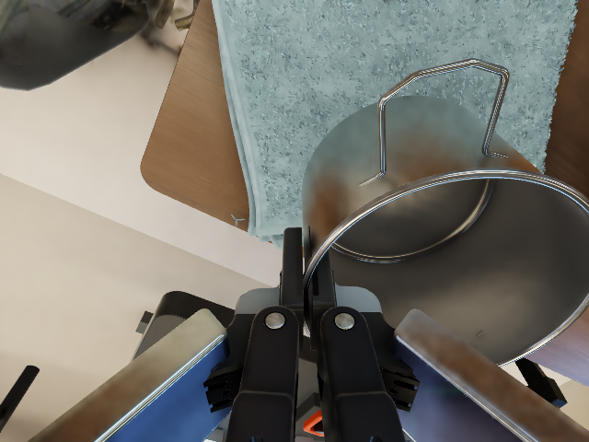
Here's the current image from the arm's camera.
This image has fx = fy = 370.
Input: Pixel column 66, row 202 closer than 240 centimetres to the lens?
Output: Yes.
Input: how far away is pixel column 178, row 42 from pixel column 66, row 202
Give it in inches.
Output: 23.9 inches or so.
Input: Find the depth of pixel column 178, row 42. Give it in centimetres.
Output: Close to 82.8 centimetres.
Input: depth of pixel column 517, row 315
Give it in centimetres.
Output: That's 13.9 centimetres.
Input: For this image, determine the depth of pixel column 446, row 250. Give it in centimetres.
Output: About 18.4 centimetres from the camera.
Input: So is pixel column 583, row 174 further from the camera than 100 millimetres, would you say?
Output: Yes.
